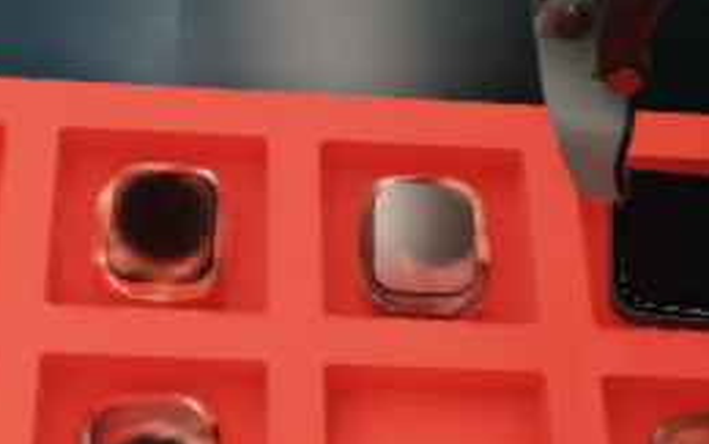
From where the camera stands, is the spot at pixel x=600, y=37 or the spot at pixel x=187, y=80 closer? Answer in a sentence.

Comparing the spot at pixel x=600, y=37 with the spot at pixel x=187, y=80, the nearer to the camera is the spot at pixel x=600, y=37.

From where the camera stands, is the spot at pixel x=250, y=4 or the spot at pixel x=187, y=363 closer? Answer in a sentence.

Comparing the spot at pixel x=250, y=4 with the spot at pixel x=187, y=363, the nearer to the camera is the spot at pixel x=187, y=363.

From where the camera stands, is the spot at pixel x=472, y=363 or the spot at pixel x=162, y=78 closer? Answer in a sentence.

Comparing the spot at pixel x=472, y=363 with the spot at pixel x=162, y=78, the nearer to the camera is the spot at pixel x=472, y=363.

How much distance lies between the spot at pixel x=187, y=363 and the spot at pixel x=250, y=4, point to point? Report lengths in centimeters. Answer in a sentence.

The Euclidean distance from the spot at pixel x=187, y=363 to the spot at pixel x=250, y=4 measures 13.0 centimeters.

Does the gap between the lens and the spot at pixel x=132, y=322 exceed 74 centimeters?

No.

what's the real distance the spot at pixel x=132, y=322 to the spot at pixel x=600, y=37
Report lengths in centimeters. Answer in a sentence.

The distance from the spot at pixel x=132, y=322 to the spot at pixel x=600, y=37 is 13.5 centimeters.

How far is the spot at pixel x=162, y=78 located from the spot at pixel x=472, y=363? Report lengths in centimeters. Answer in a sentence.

As the crow flies, the spot at pixel x=162, y=78 to the spot at pixel x=472, y=363 is 12.8 centimeters.

